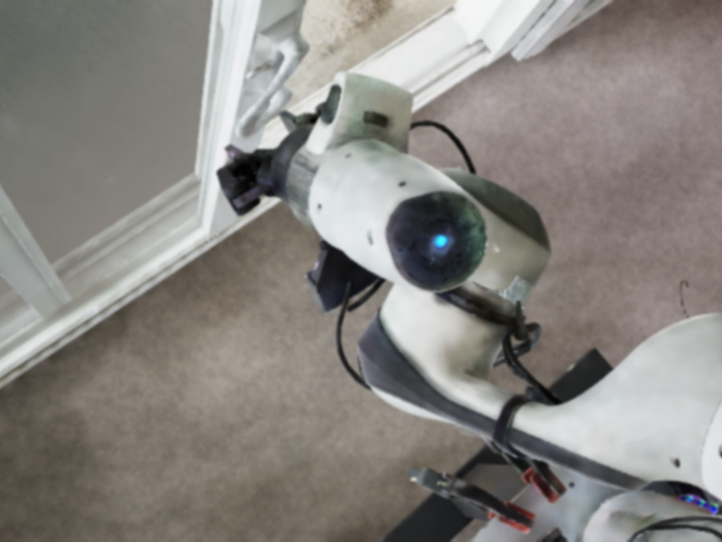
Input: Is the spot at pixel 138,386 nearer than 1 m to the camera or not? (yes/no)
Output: No
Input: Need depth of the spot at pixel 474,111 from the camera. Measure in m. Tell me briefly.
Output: Depth: 2.24 m.
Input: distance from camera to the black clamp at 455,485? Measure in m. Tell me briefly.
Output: Estimated at 1.38 m.
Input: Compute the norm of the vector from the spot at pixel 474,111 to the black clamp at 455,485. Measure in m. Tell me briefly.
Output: Estimated: 1.02 m.
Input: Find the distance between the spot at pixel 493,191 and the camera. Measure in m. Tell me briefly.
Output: About 0.90 m.
